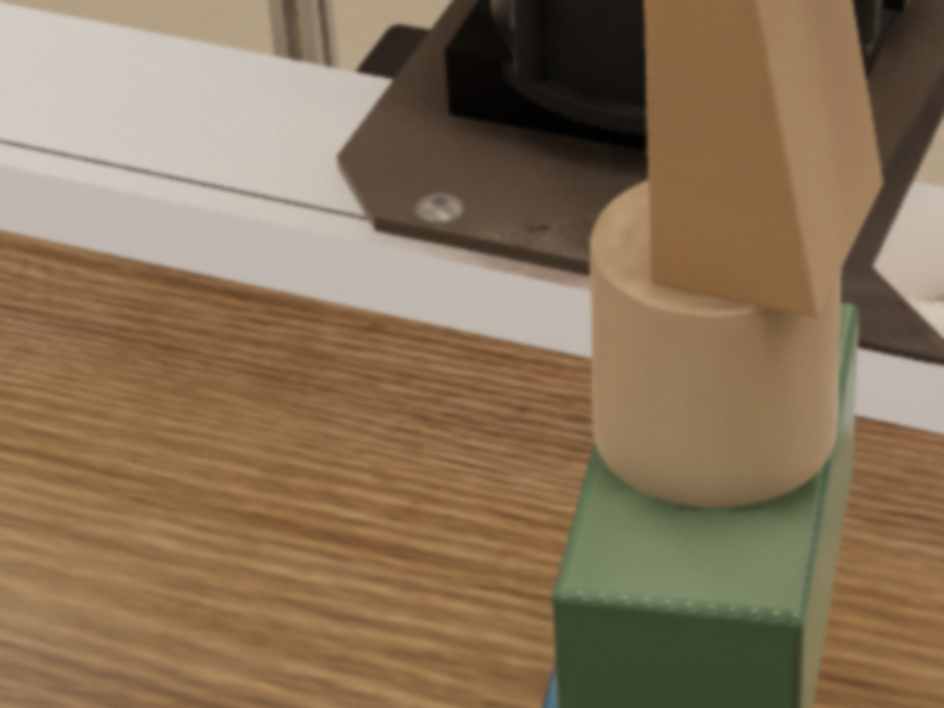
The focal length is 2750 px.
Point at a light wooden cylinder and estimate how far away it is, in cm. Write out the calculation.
Location: (702, 366)
Opposite edges: (591, 345), (838, 345)
Size in pixels = 838 − 591 = 247 px
True size ≈ 2.9 cm
Depth = focal length × true size ÷ size in pixels = 2750 × 2.9 ÷ 247 = 32.3 cm
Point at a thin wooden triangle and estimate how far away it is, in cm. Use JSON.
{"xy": [792, 68], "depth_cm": 29.9}
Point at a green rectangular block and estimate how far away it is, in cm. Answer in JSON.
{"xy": [687, 653], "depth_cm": 32.6}
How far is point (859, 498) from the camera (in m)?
0.512
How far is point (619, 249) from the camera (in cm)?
32.3
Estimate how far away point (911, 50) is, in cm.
63.7
